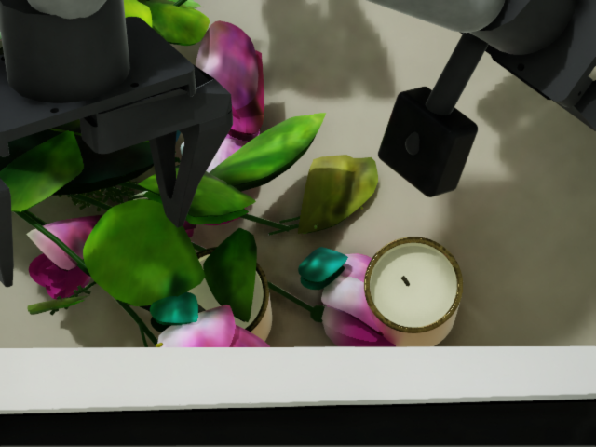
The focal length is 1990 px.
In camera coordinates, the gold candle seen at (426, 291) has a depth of 105.5 cm.
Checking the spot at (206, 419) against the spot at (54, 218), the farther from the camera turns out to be the spot at (54, 218).
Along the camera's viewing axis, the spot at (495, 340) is 110.1 cm out.
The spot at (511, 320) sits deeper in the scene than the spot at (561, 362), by 19.6 cm.
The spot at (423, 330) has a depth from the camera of 104.1 cm.
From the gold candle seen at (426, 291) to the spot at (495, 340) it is 6.8 cm.
